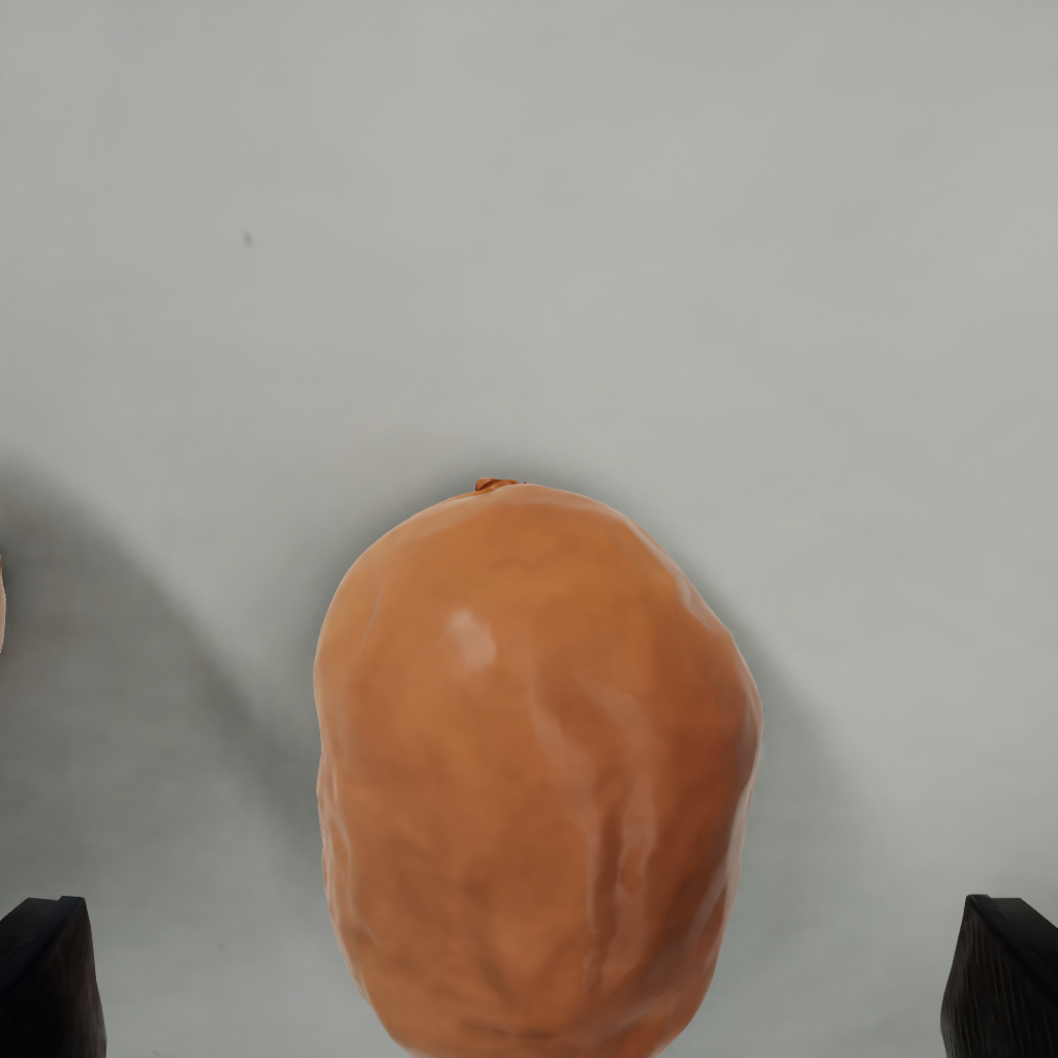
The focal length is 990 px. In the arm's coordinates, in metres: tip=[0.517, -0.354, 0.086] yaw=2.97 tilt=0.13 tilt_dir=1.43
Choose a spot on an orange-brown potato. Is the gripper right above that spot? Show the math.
Orange-brown potato: at (471, 900)
Where the gripper would land: (518, 915)
Offset right in the image ≈ -0.005 m
Offset up in the image ≈ 0.001 m
Image right, in the arm's axes = (cos(yaw), sin(yaw)) = (cos(2.97), sin(2.97)) = (-0.985, 0.171)
Image up, in the arm's axes = (-sin(yaw), cos(yaw)) = (-0.171, -0.985)
Move = offset right × image right + offset up × image up = -0.005 × (-0.985, 0.171) + 0.001 × (-0.171, -0.985) = (0.005, -0.002) m
Target = tip + move = (0.517, -0.354) + (0.005, -0.002) = (0.522, -0.356) m
Distance to move = √(0.005² + (-0.002)²) = 0.005 m
Lined up (within 0.02 m)? 0.005 < 0.02, so yes
